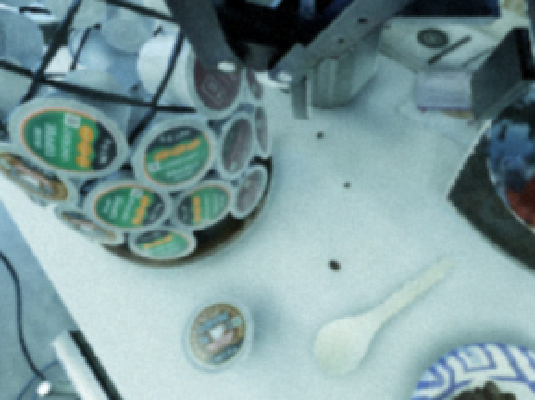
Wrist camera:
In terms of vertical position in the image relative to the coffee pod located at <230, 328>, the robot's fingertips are further up.
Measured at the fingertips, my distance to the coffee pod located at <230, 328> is 185 mm.
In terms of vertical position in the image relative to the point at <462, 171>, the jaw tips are further up.
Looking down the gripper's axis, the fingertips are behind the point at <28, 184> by 32 mm.
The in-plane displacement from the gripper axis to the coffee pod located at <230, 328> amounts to 97 mm to the left and 119 mm down.
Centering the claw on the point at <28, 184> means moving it 202 mm to the left and 29 mm down.
